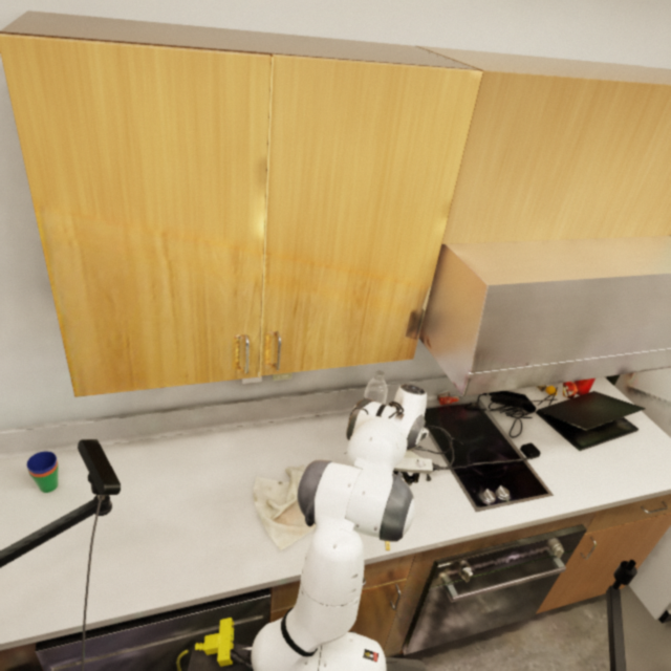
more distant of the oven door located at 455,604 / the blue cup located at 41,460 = oven door
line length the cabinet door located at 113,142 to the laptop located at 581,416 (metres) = 1.9
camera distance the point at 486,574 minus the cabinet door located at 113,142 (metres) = 0.9
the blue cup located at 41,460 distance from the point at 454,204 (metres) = 1.4
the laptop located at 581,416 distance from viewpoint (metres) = 2.1
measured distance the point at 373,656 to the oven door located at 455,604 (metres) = 1.1
